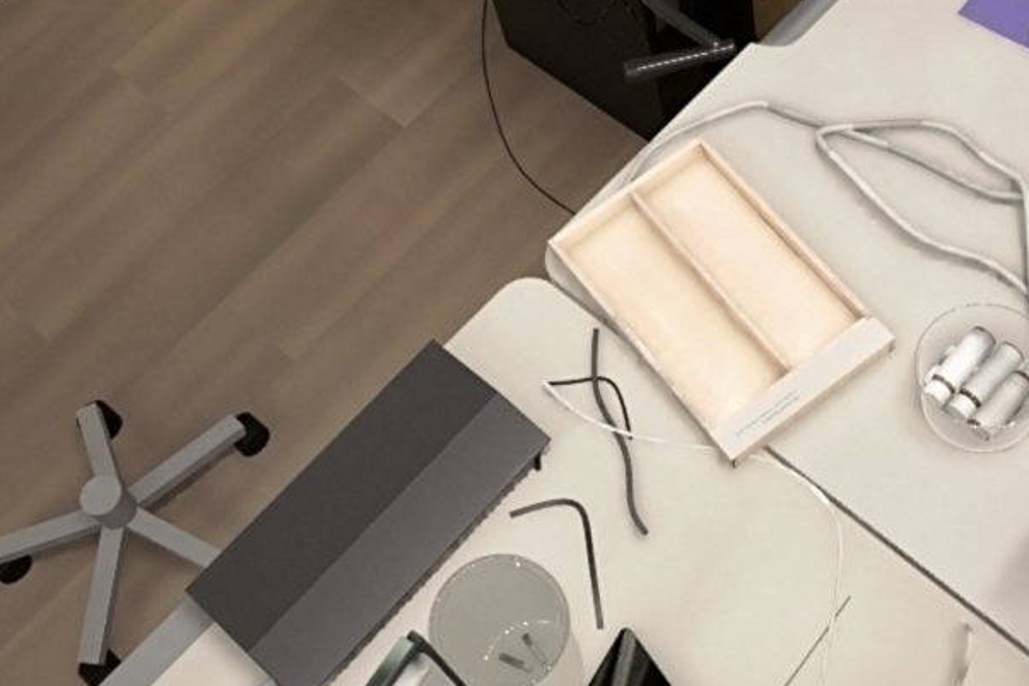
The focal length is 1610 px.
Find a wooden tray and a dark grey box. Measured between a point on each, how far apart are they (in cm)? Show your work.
Wooden tray: at (725, 358), depth: about 144.8 cm
Dark grey box: at (344, 532), depth: about 136.6 cm
Offset across the image: about 36.1 cm
Depth offset = 144.8 - 136.6 = 8.2 cm
Straight-line distance = sqrt(offset across the image^2 + depth offset^2) = sqrt(36.1^2 + 8.2^2) = 37.0 cm
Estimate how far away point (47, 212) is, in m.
2.55
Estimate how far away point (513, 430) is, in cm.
139.8
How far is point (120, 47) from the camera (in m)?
2.70
